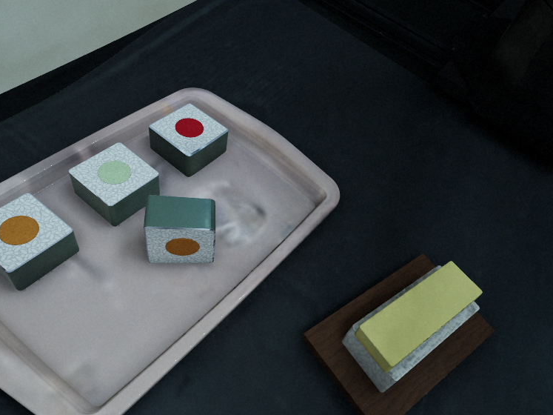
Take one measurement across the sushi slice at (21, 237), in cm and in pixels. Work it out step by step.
Real span ~ 4.2 cm
Edge pixels: (0, 207), (46, 273)
Span in the image = sqrt((46 - 0)**2 + (273 - 207)**2) = 80 px
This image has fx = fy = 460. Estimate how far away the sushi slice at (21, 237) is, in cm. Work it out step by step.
Distance = focal length * real span / span in the image = 460 * 4.2 / 80 = 24.1 cm
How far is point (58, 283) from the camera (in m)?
0.250
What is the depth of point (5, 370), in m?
0.212
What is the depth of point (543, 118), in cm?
41.0
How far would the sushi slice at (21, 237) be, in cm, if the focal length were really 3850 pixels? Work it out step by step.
Distance = focal length * real span / span in the image = 3850 * 4.2 / 80 = 202.1 cm
